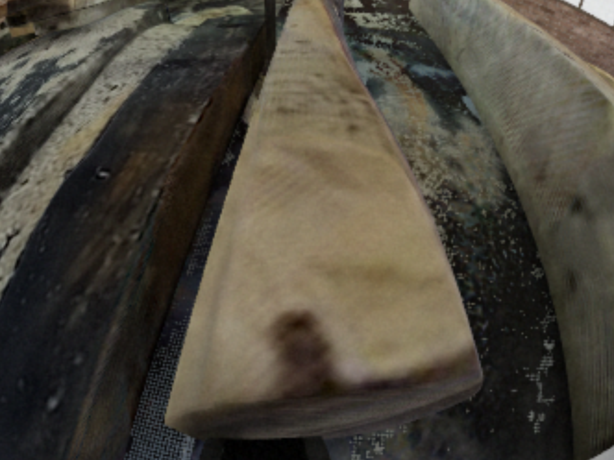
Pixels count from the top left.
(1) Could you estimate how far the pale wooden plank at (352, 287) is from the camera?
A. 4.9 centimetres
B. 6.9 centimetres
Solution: B
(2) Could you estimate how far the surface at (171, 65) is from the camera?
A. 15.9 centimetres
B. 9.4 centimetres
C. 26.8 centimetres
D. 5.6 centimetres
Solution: C
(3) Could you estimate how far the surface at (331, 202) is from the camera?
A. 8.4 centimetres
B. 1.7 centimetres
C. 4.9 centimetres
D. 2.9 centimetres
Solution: A
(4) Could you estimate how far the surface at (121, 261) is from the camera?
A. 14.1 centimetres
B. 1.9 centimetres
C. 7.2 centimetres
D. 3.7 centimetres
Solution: A
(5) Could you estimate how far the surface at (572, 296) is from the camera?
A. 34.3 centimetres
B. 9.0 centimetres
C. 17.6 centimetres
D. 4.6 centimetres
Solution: C
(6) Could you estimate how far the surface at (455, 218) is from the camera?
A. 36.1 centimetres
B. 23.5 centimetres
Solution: B
